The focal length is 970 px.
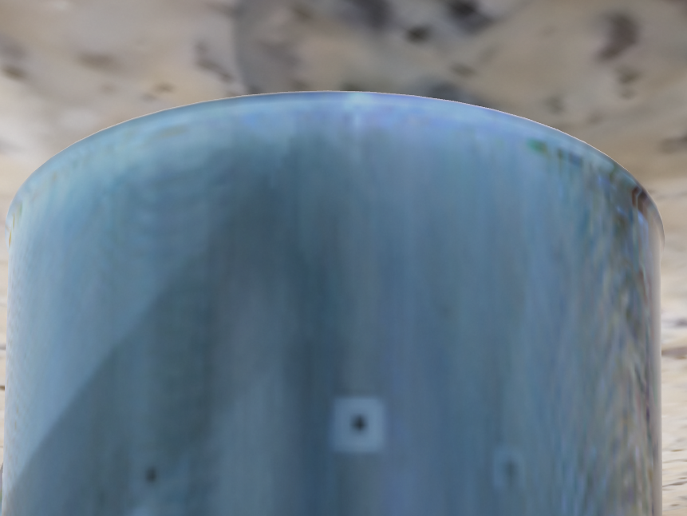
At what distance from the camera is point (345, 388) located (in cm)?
7.9

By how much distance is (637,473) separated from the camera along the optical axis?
0.294 feet

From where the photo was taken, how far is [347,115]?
0.086 m

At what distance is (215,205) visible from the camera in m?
0.085

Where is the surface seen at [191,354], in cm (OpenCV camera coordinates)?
(-1.3, 0.8, 8.2)

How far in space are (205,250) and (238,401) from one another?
0.014 meters

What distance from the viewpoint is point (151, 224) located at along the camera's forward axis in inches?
3.41

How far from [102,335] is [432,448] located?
1.22 inches

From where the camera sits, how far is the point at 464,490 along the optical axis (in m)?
0.077

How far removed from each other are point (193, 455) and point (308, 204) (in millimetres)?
23

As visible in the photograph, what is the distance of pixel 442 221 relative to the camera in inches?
3.31

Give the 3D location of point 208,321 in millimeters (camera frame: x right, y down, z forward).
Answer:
(-11, 5, 82)

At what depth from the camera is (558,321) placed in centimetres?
8.6

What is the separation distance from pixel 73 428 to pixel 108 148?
0.026 metres

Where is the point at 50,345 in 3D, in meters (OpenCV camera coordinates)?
(-0.027, 0.008, 0.091)

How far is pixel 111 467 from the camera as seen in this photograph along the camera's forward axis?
0.082 metres
